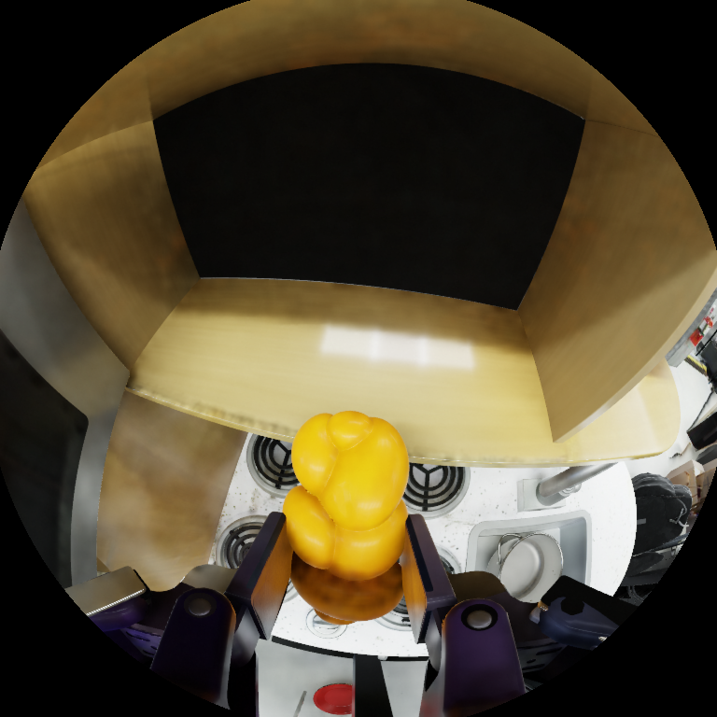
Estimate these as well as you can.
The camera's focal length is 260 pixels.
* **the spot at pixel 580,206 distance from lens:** 9.5 cm
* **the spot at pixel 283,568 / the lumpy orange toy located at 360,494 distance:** 3.3 cm
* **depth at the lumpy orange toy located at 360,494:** 6.2 cm
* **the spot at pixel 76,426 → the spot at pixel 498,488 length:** 46.8 cm
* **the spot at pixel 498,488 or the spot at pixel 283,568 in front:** The spot at pixel 283,568
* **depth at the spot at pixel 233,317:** 18.2 cm
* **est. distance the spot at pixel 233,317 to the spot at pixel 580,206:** 25.4 cm
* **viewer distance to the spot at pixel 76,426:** 7.9 cm
